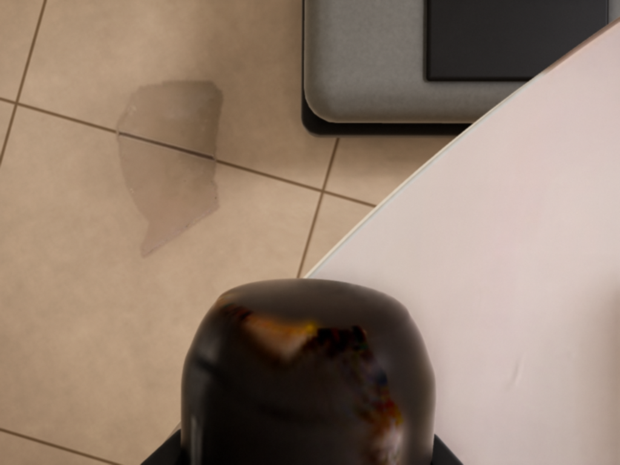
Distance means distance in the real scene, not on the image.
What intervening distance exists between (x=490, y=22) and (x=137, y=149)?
51.2 centimetres

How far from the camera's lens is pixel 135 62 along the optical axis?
943 millimetres

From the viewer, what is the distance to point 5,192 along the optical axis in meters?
0.950

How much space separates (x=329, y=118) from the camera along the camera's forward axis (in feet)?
2.526

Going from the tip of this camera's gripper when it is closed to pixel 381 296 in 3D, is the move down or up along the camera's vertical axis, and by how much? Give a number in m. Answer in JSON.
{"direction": "up", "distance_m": 0.029}

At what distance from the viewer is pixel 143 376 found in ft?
3.104

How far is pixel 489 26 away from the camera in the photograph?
28.43 inches

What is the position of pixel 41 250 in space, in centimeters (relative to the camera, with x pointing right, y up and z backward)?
(-39.0, -2.6, -94.9)

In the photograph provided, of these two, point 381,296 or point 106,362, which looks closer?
point 381,296

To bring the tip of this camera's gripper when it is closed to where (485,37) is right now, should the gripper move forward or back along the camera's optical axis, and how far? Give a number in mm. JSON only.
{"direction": "forward", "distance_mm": 609}

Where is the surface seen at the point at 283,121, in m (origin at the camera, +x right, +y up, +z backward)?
(-0.039, 0.159, -0.937)

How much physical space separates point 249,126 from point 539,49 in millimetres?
407

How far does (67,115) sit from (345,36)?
44.8 centimetres

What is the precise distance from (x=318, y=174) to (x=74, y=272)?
15.03 inches

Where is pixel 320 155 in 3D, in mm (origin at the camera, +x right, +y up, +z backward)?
(15, 110, -936)

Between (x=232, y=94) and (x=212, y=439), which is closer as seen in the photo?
(x=212, y=439)

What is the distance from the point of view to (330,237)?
3.073ft

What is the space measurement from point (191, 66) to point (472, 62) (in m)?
0.415

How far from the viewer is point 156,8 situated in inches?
37.07

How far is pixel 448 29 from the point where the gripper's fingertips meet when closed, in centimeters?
68.3

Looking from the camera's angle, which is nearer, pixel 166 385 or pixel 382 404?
pixel 382 404

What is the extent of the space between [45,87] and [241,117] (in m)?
0.289

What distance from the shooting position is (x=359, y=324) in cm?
8.8

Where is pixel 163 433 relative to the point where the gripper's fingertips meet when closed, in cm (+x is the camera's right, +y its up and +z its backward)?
(-21.2, -25.2, -83.3)

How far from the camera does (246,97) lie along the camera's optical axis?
0.939 meters
